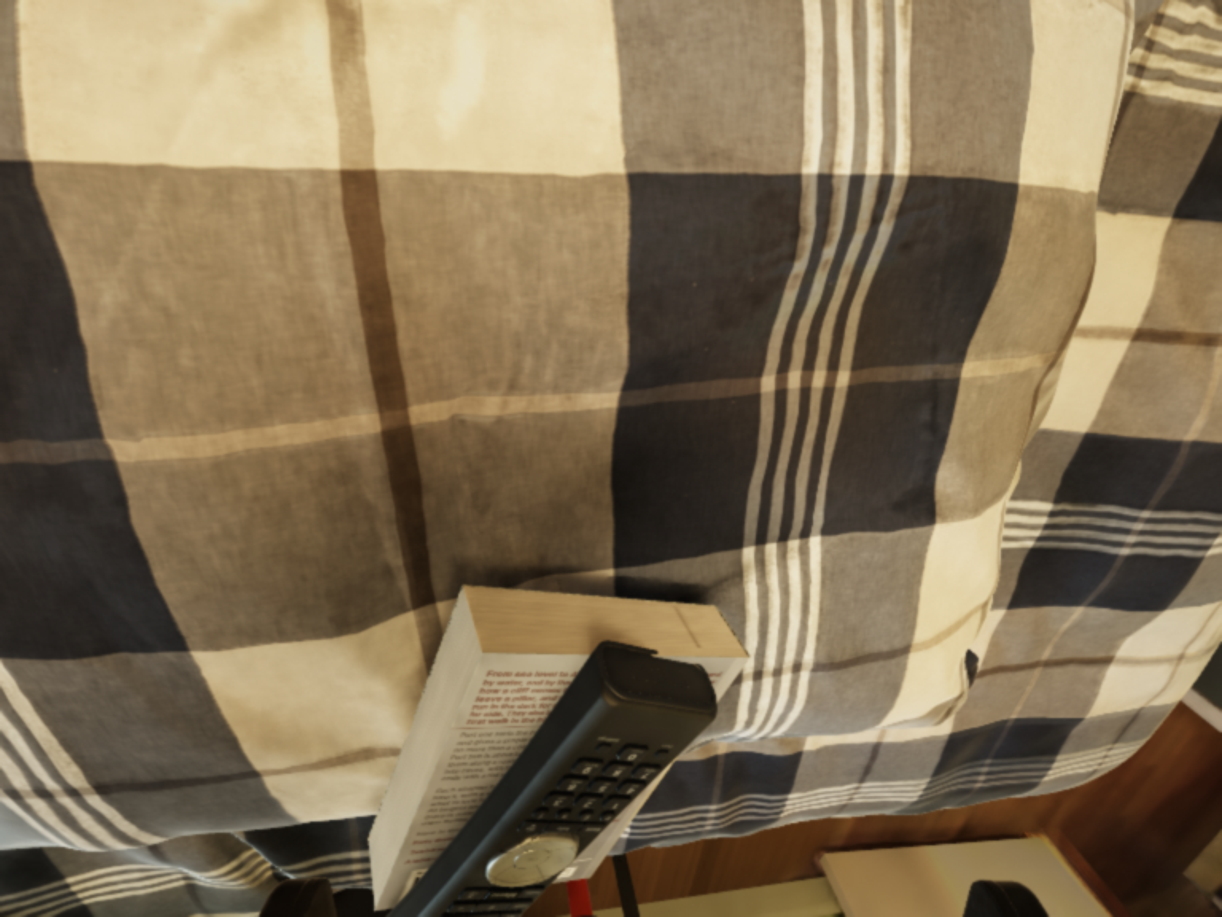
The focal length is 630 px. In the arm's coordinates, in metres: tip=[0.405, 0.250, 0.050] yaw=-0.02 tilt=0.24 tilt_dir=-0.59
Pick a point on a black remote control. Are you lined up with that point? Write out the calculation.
Black remote control: at (576, 790)
Going straight down, the gripper lands at: (544, 443)
Gap right in the picture ≈ -0.001 m
Gap up in the picture ≈ -0.101 m
Picture right, in the arm's axes = (cos(yaw), sin(yaw)) = (cos(-0.02), sin(-0.02)) = (1.000, -0.020)
Picture up, in the arm's axes = (-sin(yaw), cos(yaw)) = (0.020, 1.000)
Move = gap right × picture right + gap up × picture up = -0.001 × (1.000, -0.020) + (-0.101) × (0.020, 1.000) = (-0.003, -0.101) m
New position = tip + move = (0.405, 0.250) + (-0.003, -0.101) = (0.402, 0.149) m
Distance to move = √((-0.003)² + (-0.101)²) = 0.101 m
Lined up (within 0.02 m)? 0.101 ≥ 0.02, so no
